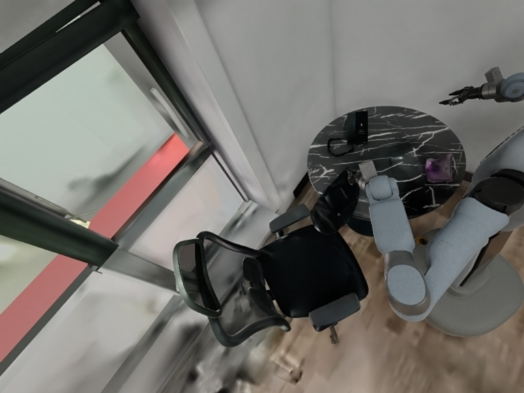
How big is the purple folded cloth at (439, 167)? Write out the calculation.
Physical size ≈ 12.8 cm
Endpoints: (439, 158), (439, 182)
Apparent size = 182 − 158 = 24 px
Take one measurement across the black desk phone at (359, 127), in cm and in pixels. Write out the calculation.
Physical size ≈ 20.1 cm
Endpoints: (359, 111), (359, 144)
Apparent size = 144 − 111 = 33 px
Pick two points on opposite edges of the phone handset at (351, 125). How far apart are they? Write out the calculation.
Physical size ≈ 19.0 cm
Endpoints: (351, 113), (351, 143)
Apparent size = 143 − 113 = 30 px
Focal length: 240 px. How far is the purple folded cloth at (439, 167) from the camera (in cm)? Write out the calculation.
Depth = focal length × physical size / apparent size = 240 × 12.8 / 24 = 128.0 cm
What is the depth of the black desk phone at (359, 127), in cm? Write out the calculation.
Depth = focal length × physical size / apparent size = 240 × 20.1 / 33 = 146.2 cm
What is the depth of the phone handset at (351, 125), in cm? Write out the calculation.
Depth = focal length × physical size / apparent size = 240 × 19.0 / 30 = 152.0 cm
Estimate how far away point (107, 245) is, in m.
1.259
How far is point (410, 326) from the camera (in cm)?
152.7
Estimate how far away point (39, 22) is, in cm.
60.9
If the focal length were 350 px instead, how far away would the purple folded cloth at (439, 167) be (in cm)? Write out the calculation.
Depth = focal length × physical size / apparent size = 350 × 12.8 / 24 = 186.7 cm
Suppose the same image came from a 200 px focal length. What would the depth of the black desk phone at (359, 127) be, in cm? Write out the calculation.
Depth = focal length × physical size / apparent size = 200 × 20.1 / 33 = 121.8 cm
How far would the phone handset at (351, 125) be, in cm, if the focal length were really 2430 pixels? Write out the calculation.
Depth = focal length × physical size / apparent size = 2430 × 19.0 / 30 = 1539.0 cm
